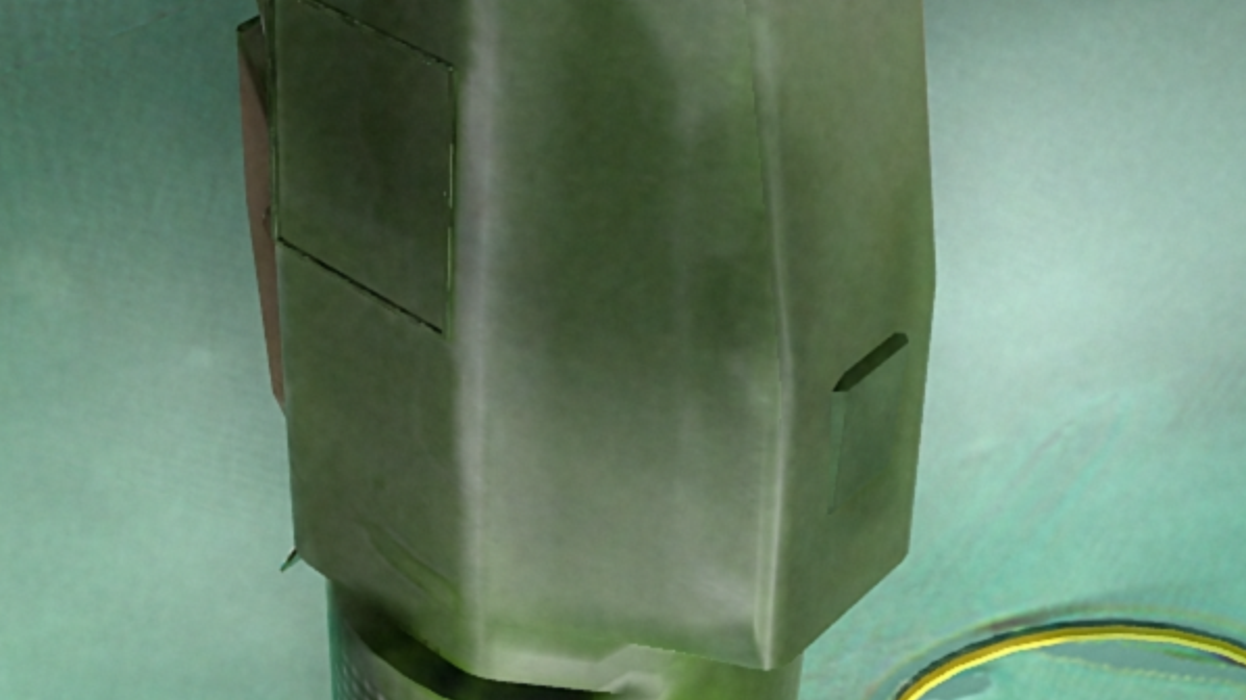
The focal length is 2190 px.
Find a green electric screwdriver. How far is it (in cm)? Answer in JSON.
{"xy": [555, 219], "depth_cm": 14.4}
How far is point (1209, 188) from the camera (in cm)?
22.8
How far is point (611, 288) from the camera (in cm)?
14.6
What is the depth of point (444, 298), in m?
0.151
